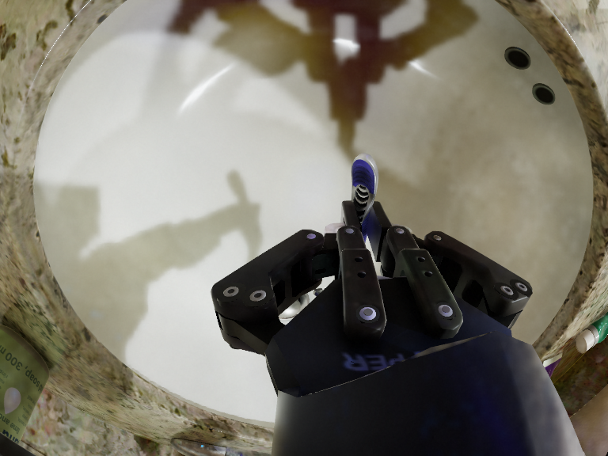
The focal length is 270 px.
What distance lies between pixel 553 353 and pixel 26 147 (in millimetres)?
448

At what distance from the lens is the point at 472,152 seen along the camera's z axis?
17.8 centimetres

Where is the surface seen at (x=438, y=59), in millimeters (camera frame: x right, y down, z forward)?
(82, -102, 128)

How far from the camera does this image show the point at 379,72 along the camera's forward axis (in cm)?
14.7

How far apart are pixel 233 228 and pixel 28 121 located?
194 millimetres

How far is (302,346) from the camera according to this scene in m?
0.070

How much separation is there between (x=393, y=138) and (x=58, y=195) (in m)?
0.238

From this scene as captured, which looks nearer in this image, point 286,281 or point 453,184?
point 286,281

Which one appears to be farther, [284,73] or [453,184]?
[453,184]

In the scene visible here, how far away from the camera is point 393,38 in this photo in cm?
12.3

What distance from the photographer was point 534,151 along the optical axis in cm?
14.8

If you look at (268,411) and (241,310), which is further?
(268,411)

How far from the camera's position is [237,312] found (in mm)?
83

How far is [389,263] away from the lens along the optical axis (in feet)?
0.421

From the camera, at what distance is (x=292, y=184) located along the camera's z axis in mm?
221

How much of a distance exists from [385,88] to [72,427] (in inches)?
17.25

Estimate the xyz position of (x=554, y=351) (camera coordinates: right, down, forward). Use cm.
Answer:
(27.0, 13.3, 18.0)
